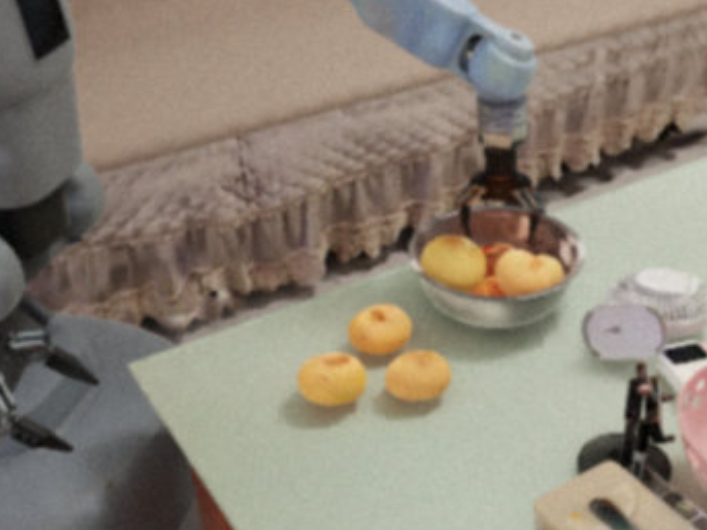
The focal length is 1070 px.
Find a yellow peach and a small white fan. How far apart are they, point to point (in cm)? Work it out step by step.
Yellow peach: pixel (314, 384), depth ≈ 140.2 cm
Small white fan: pixel (629, 320), depth ≈ 147.8 cm
Gap across the image ≈ 43.4 cm
Depth gap = 147.8 - 140.2 = 7.6 cm
Total distance = √(gap across the image² + depth gap²) = √(43.4² + 7.6²) = 44.1 cm
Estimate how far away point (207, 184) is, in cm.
211.3
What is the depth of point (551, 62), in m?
2.480
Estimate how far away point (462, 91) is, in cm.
237.1
